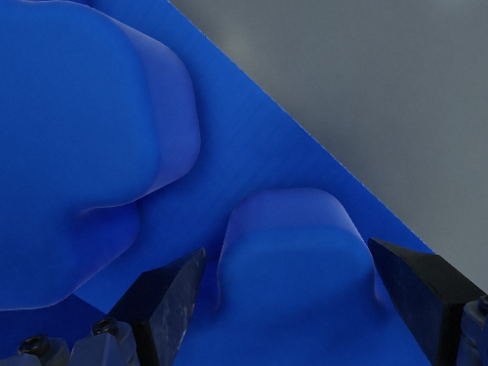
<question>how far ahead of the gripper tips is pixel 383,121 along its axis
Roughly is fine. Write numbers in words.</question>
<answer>seven inches</answer>
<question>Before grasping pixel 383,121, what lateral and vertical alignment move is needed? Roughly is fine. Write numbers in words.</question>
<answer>four inches right, two inches up</answer>
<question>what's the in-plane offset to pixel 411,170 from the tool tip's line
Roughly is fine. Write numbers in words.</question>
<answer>five inches right, zero inches up</answer>
